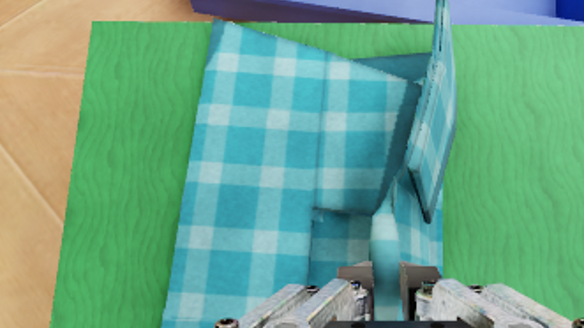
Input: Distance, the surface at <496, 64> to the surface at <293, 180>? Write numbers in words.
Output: one hundred seventy-seven millimetres
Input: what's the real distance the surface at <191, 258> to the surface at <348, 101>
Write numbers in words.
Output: one hundred forty-four millimetres
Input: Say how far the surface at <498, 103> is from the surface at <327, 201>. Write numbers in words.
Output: one hundred forty-eight millimetres
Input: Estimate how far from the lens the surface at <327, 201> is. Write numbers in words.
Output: three hundred thirty-four millimetres
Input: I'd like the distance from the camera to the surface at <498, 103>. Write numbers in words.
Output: three hundred sixty-eight millimetres
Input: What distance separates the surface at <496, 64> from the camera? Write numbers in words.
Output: three hundred seventy-seven millimetres
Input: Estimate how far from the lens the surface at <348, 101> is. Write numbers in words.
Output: three hundred fifty-six millimetres
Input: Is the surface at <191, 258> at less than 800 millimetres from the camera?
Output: yep
